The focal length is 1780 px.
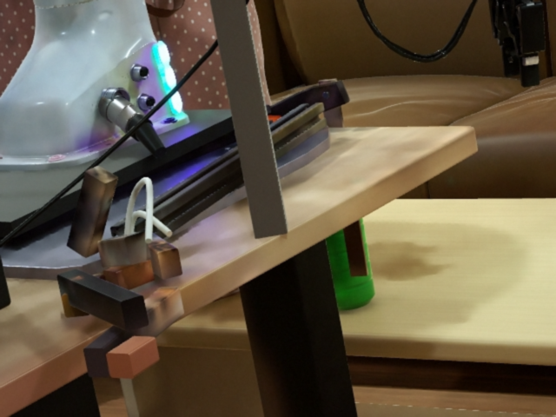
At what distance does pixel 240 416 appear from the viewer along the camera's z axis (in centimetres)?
250.4

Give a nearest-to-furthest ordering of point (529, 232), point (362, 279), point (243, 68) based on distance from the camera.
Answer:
point (243, 68) → point (362, 279) → point (529, 232)

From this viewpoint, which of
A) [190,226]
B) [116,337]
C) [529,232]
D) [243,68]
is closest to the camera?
[116,337]

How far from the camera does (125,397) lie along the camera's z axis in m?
2.31

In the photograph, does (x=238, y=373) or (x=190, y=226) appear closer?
(x=190, y=226)

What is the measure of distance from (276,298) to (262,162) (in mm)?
358

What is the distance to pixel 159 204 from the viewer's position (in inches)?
59.83

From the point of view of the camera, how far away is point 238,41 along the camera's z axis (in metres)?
1.44

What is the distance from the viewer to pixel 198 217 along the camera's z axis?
5.123ft

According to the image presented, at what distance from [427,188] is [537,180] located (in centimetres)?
19.9

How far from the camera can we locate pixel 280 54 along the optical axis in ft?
11.83

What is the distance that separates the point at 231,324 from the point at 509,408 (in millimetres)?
862

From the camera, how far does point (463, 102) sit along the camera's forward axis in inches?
121.42

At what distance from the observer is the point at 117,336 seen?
4.067 ft

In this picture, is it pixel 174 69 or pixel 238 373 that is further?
pixel 238 373

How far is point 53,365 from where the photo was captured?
1276 mm

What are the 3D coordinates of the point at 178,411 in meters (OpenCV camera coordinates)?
(-0.133, 0.272, 2.380)

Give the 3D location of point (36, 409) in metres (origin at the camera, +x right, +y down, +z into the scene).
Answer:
(-0.193, 0.160, 1.414)

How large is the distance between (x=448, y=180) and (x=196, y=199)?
1335 millimetres

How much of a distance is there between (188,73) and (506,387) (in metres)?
1.65

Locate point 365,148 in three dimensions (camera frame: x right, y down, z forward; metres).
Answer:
(0.084, -0.057, 1.713)

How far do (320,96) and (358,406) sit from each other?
953 mm

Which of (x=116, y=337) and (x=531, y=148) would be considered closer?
(x=116, y=337)
